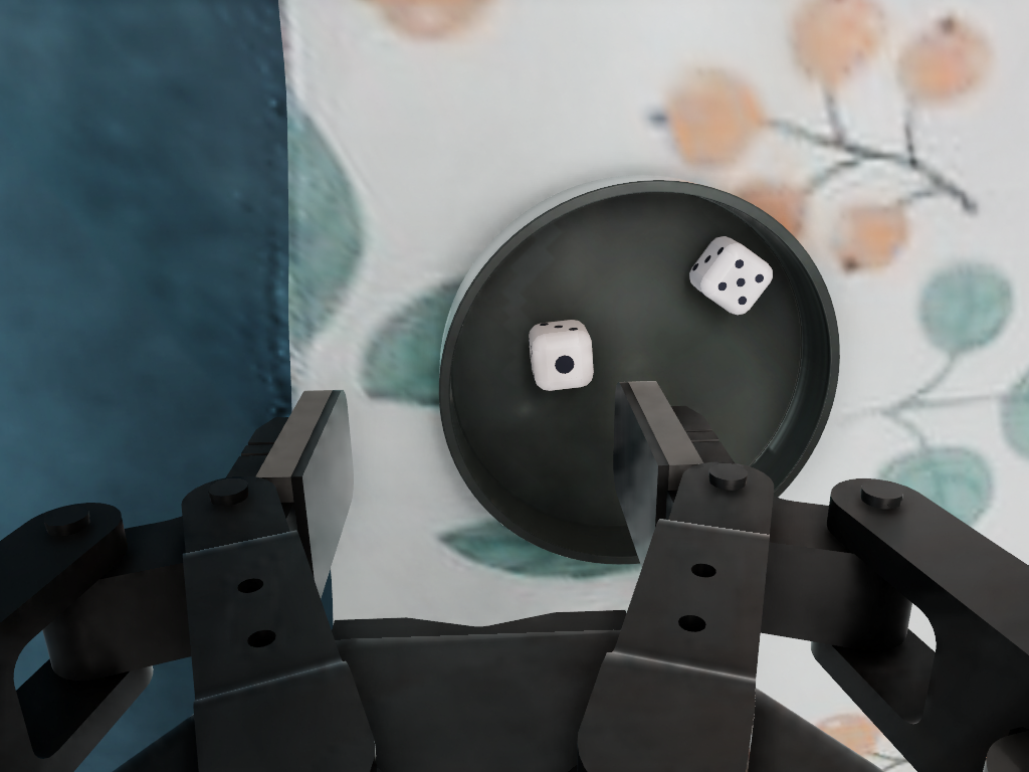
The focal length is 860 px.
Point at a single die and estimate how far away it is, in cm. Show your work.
Position in the image: (568, 368)
Edge pixels: (557, 321), (565, 388)
Span in pixels = √((565 − 557)² + (388 − 321)²) = 67 px
Real span ≈ 1.4 cm
Depth = focal length × real span / span in pixels = 860 × 1.4 / 67 = 18.0 cm
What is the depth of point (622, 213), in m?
0.174
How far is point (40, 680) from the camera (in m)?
0.109
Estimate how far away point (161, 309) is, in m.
0.175
